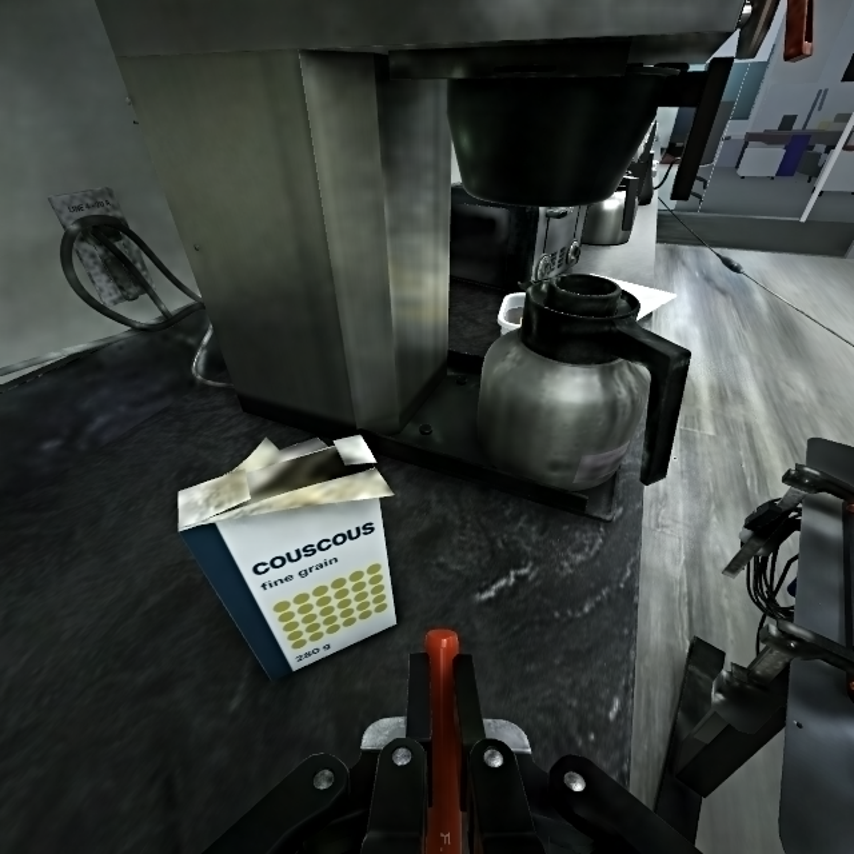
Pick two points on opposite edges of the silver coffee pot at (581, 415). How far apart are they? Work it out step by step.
True size: about 16.9 cm
Opposite edges: (483, 366), (680, 407)
Size in pixels = sqrt((680 - 483)^2 + (407 - 366)^2) = 201 px
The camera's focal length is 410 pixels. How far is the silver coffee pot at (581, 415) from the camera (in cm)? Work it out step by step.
Distance = focal length * true size / size in pixels = 410 * 16.9 / 201 = 34.5 cm
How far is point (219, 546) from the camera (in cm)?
19.9
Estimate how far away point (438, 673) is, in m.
0.141
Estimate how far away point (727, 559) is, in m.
1.323
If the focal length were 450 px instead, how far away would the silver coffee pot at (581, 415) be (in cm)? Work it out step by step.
Distance = focal length * true size / size in pixels = 450 * 16.9 / 201 = 37.8 cm
